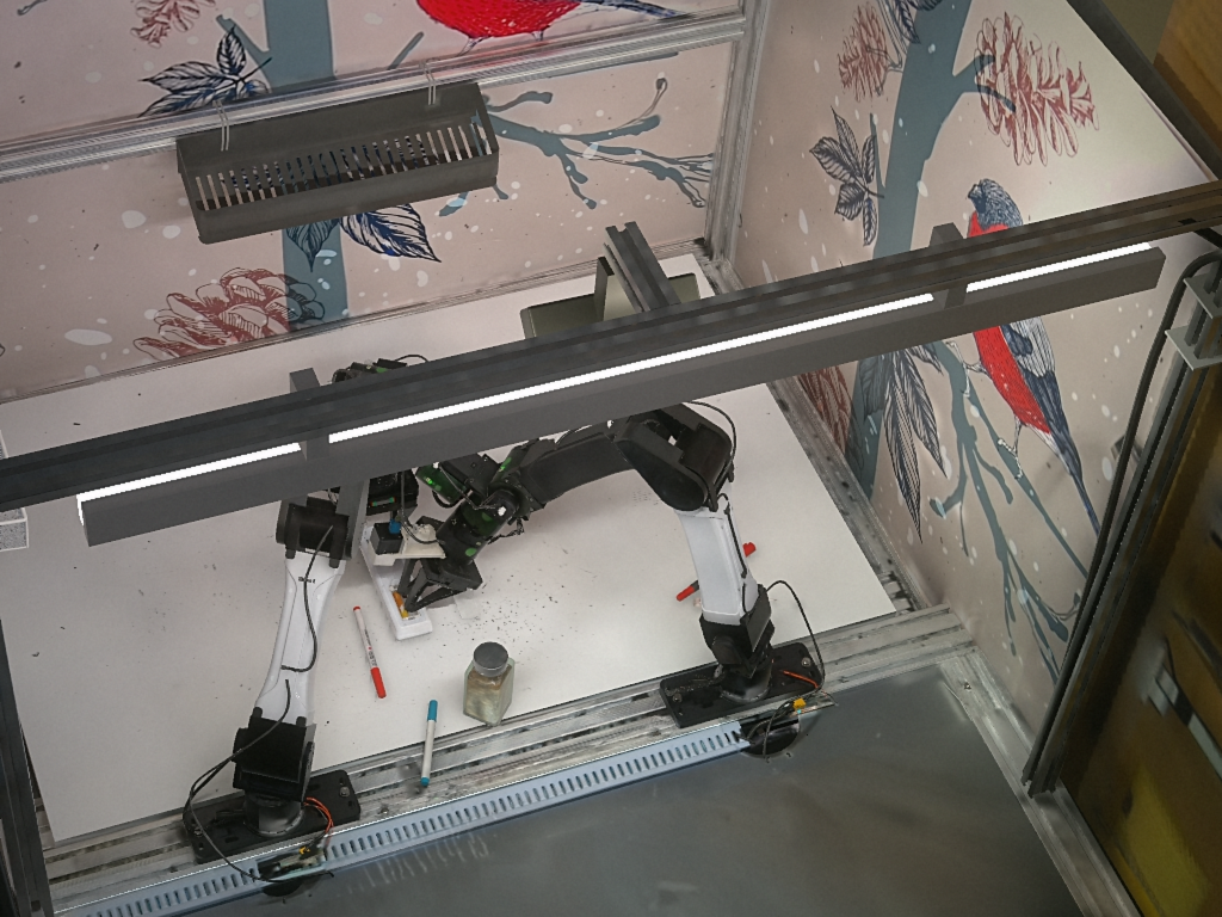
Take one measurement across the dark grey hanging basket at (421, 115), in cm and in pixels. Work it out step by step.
Physical span: about 40.7 cm
Edge pixels: (181, 178), (489, 116)
Span in the image = sqrt((489 - 181)^2 + (178 - 116)^2) = 314 px
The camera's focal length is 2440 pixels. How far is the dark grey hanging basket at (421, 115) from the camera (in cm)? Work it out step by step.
Distance from the camera = focal length * physical span / span in the image = 2440 * 40.7 / 314 = 316.3 cm
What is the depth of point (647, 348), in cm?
207.8
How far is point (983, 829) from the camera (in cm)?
295.5
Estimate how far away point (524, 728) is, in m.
3.005
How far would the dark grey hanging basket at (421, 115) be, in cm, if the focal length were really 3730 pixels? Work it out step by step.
Distance from the camera = focal length * physical span / span in the image = 3730 * 40.7 / 314 = 483.5 cm
